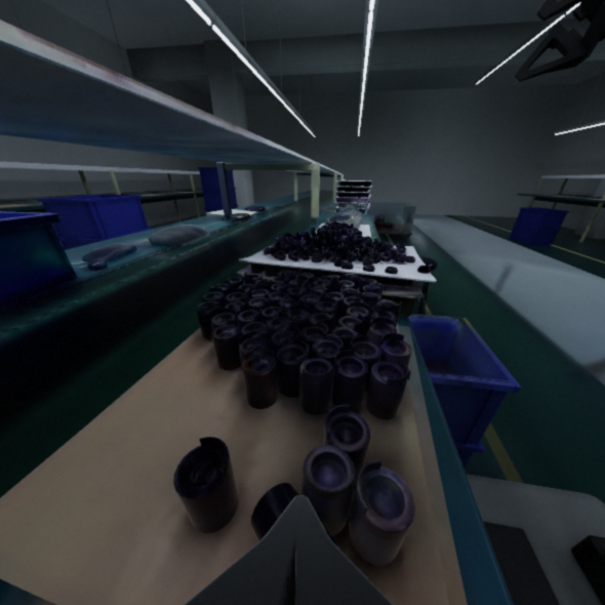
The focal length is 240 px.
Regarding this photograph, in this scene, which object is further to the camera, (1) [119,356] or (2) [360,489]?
(1) [119,356]

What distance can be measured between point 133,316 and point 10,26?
0.42 metres

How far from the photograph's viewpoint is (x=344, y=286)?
36.7 centimetres

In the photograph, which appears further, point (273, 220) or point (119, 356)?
point (273, 220)

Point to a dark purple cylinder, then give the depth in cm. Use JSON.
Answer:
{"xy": [355, 369], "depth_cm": 21.7}

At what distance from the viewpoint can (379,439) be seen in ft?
0.64

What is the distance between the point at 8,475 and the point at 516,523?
1.01 m

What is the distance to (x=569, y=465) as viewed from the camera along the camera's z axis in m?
0.89

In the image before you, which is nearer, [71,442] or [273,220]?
[71,442]

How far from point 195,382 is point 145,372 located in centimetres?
16.9

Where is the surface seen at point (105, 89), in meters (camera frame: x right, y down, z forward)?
(-0.198, -0.215, 0.262)

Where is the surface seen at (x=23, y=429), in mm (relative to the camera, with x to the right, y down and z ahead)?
(-324, 149, 288)

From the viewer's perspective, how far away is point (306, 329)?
0.27 meters

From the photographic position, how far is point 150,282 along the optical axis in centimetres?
69.8

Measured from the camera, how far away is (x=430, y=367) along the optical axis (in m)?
0.91

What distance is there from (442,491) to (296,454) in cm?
14.5

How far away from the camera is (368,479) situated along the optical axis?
0.425 feet

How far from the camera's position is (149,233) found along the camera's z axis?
1.29 metres
